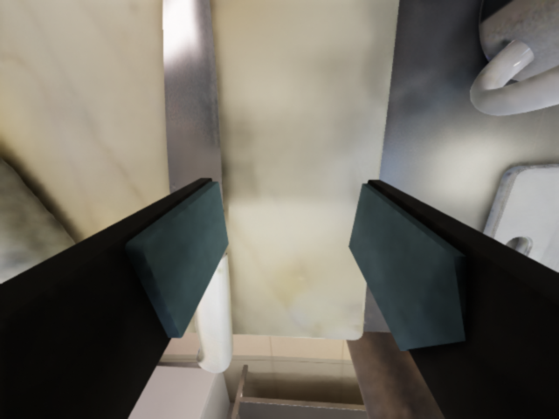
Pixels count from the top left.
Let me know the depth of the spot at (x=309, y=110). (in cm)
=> 10.6 centimeters or so.
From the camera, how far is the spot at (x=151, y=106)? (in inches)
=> 4.4 inches.
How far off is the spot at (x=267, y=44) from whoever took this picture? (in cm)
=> Close to 9.8 centimeters.
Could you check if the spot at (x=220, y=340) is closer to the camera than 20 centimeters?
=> Yes.
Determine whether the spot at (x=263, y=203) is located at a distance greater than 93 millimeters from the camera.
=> Yes.
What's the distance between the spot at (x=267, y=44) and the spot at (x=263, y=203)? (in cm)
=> approx 9.3 centimeters
